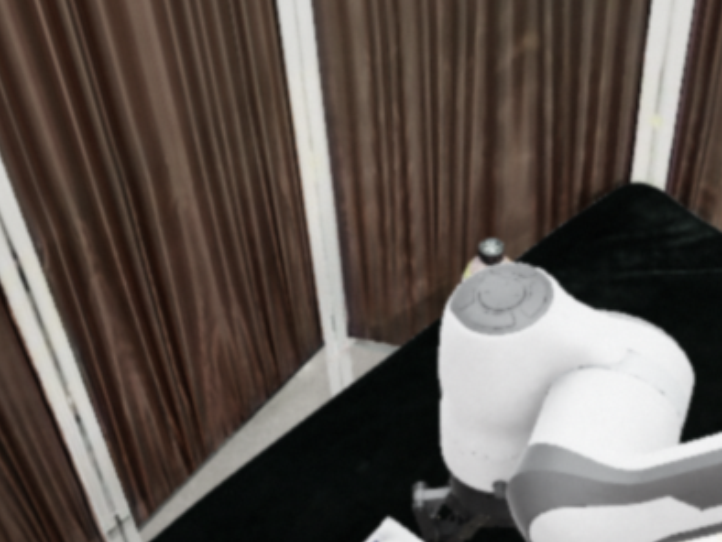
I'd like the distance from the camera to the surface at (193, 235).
176 centimetres
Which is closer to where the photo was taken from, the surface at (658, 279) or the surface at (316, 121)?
the surface at (658, 279)
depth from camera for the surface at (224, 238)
183 centimetres
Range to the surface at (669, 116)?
168 centimetres
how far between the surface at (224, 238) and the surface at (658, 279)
63 centimetres
